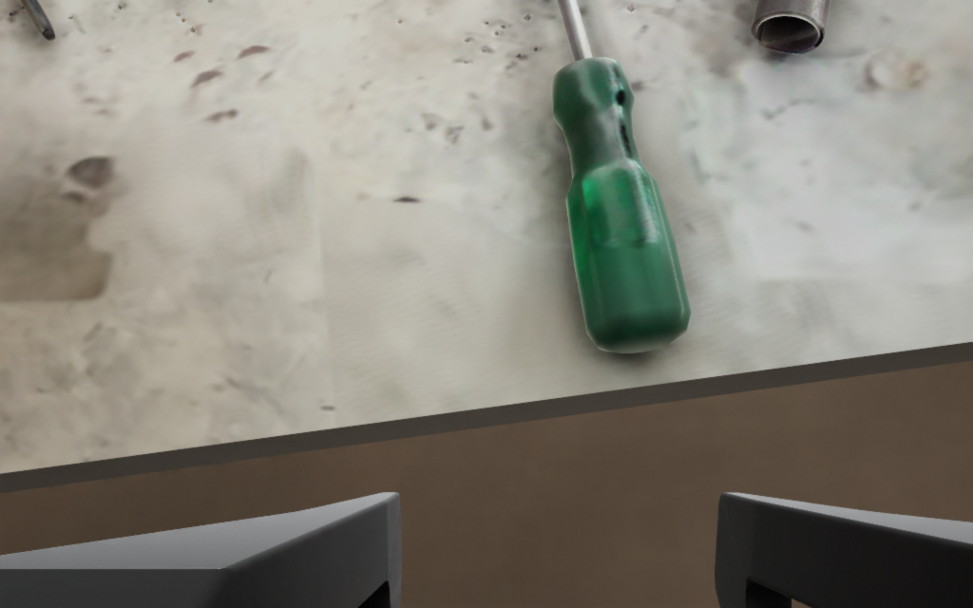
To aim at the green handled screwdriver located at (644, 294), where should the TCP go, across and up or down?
Shift it 3.0 centimeters to the right and 1.0 centimeters up.
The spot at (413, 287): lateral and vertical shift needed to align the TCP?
It needs 3.1 centimeters to the left and 0.6 centimeters up.
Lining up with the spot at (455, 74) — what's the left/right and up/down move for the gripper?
That's 2.0 centimeters to the left and 6.6 centimeters up.
